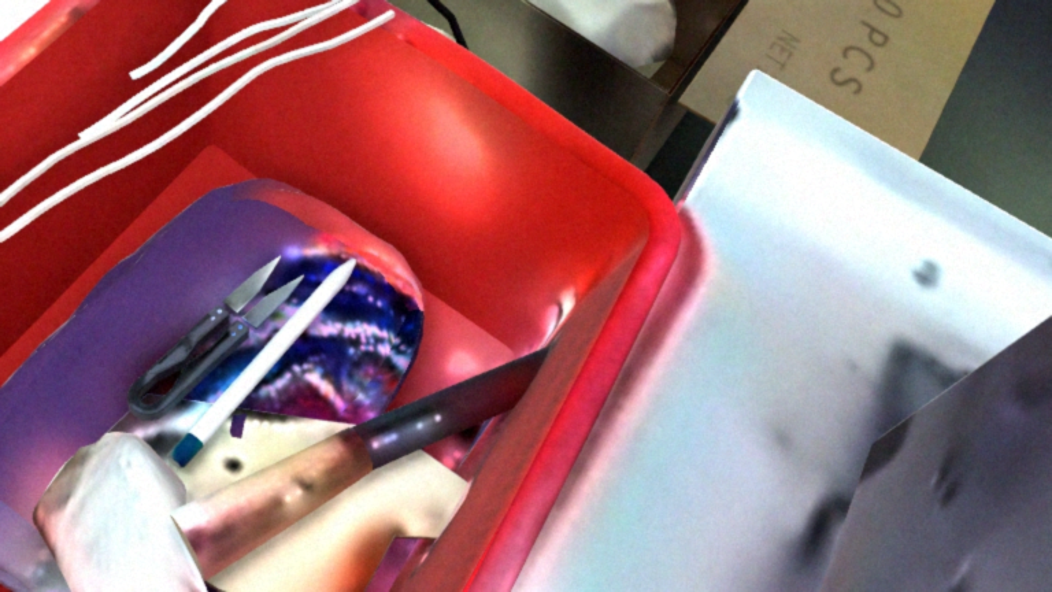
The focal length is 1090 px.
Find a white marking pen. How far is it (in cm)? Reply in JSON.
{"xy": [328, 293], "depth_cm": 54.9}
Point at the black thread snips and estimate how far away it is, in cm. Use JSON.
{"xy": [181, 351], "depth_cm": 51.3}
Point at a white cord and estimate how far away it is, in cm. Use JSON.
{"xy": [114, 166], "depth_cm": 48.0}
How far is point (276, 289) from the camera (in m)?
0.554
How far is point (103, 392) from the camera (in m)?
0.507
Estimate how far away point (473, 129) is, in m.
0.536
